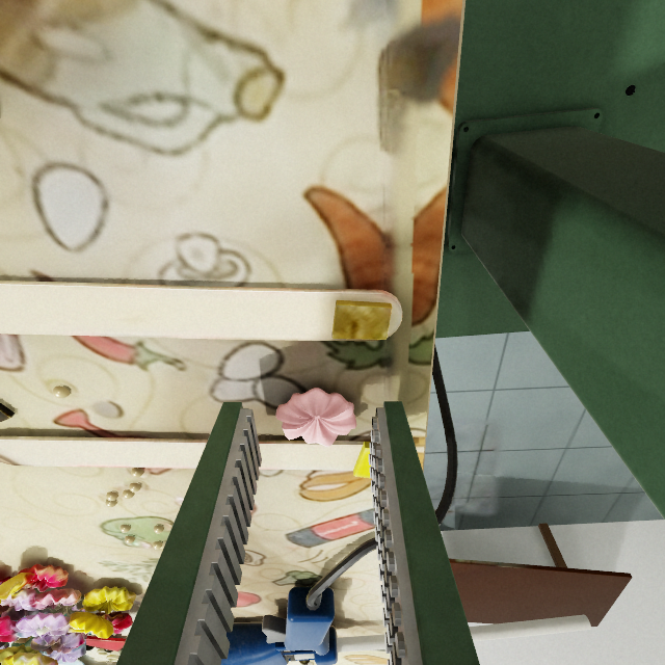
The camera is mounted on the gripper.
### Am I right that the wooden stick at (94, 300) is closer to the camera than point (493, 595), or not? (Y/N)
Y

### Work out how far the black power cord at (447, 495) is from the camera's viewpoint.
6.2in

### Going by depth from the camera, is the yellow petal at (20, 580) the nearer one relative to the gold rectangular tile at (378, 314)? (Y/N)
N

### Find which of the pink flower at (322, 409) and point (626, 188) lies farther from the camera.
point (626, 188)

### Ranking point (389, 432) and point (601, 402) by distance from the camera, which comes out farther?
point (601, 402)

### What's the camera's distance to point (487, 111)?
19.1in

### Which is farther away in this picture, point (502, 59) or point (268, 622)?
point (502, 59)

